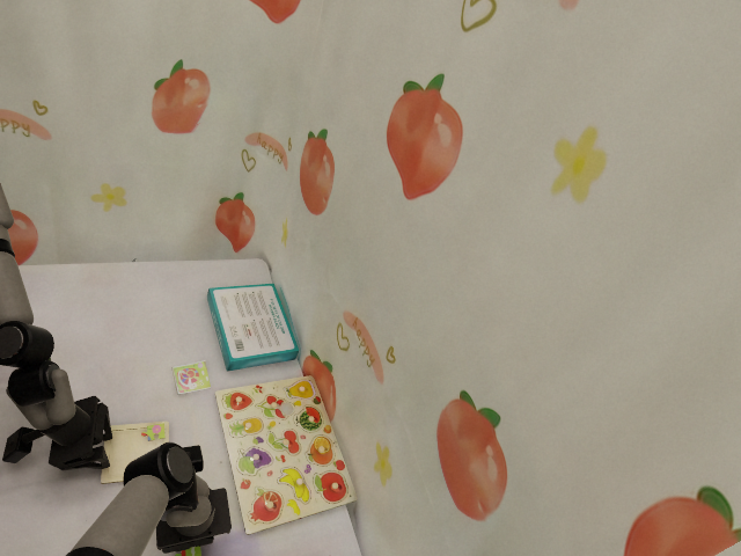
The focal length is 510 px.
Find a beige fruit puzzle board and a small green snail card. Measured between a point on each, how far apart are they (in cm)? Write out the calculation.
Beige fruit puzzle board: pixel (250, 482), depth ~ 92.1 cm
Small green snail card: pixel (191, 373), depth ~ 104.9 cm
Difference across the image ~ 23.0 cm
Depth difference = 104.9 - 92.1 = 12.8 cm
Distance = sqrt(difference across the image**2 + depth difference**2) = sqrt(23.0**2 + 12.8**2) = 26.3 cm
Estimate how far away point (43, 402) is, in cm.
76.2
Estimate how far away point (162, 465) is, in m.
0.599
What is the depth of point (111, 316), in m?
1.094
